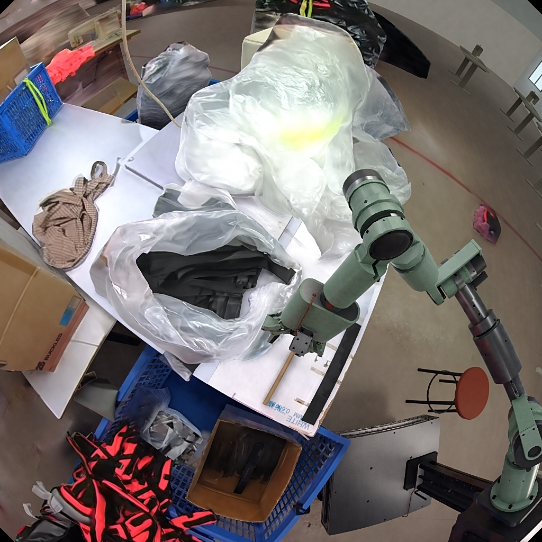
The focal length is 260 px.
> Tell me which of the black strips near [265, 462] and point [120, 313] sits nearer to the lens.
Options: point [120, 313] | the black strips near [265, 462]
point [120, 313]
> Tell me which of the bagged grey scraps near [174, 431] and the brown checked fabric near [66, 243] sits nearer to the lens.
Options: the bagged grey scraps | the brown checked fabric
the brown checked fabric
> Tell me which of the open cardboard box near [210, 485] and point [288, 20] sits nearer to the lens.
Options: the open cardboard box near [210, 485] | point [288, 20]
point [288, 20]
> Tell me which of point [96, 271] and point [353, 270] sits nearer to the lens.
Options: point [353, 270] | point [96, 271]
point [353, 270]
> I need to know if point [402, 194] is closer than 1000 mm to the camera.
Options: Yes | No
Yes
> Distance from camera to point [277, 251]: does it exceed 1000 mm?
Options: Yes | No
No
